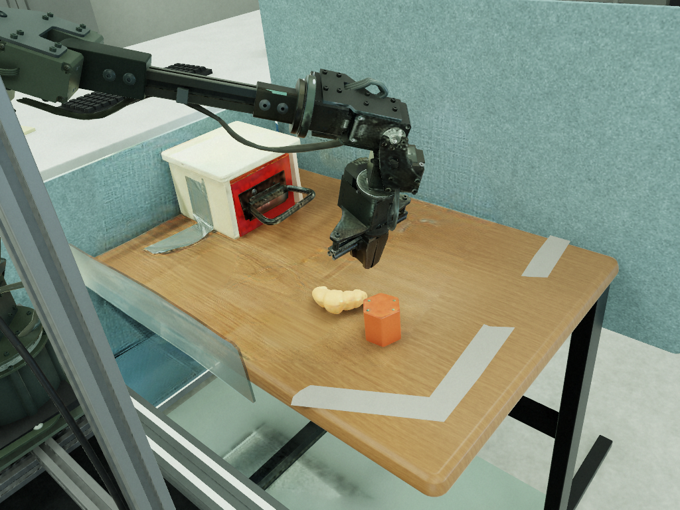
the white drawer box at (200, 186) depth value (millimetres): 843
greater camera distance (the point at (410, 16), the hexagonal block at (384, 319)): point at (410, 16)
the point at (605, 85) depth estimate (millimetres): 643
